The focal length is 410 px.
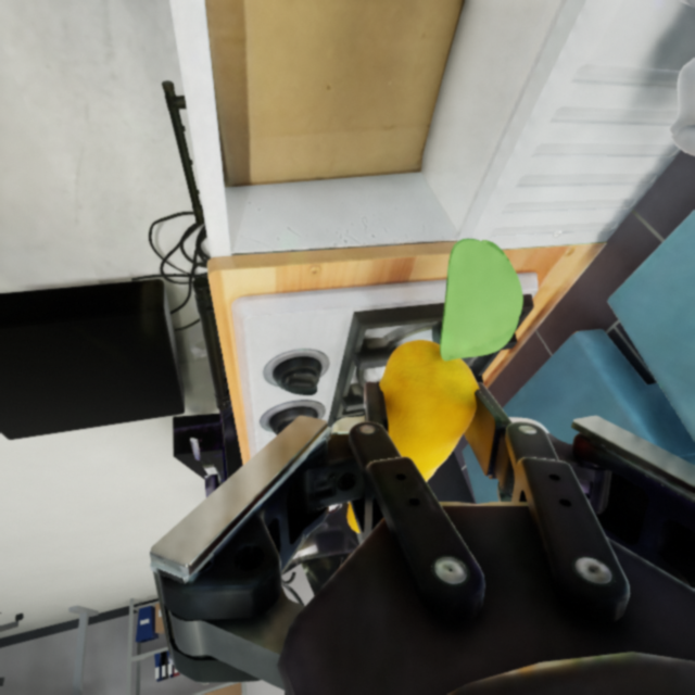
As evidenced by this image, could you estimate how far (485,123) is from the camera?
0.236 m

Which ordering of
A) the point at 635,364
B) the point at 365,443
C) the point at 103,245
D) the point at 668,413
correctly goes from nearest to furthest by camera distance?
the point at 365,443 < the point at 668,413 < the point at 635,364 < the point at 103,245

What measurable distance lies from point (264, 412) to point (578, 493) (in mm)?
286

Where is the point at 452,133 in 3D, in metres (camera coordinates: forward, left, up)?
(0.270, -0.070, 0.142)

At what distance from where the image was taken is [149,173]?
74.0 centimetres

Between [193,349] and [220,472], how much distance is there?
2.121 ft

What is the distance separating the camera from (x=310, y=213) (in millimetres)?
267

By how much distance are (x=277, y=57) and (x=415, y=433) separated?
21.6cm

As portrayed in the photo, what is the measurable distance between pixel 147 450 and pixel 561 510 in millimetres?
1771

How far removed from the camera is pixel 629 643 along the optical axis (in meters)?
0.066

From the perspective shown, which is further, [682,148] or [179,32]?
[682,148]

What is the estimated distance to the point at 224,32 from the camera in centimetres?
20.6

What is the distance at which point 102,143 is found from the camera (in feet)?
2.237

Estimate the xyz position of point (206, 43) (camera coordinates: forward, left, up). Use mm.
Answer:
(154, 53, 115)

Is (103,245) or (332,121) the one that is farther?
(103,245)

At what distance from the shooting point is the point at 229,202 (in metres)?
0.262

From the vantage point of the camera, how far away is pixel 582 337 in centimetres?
29.4
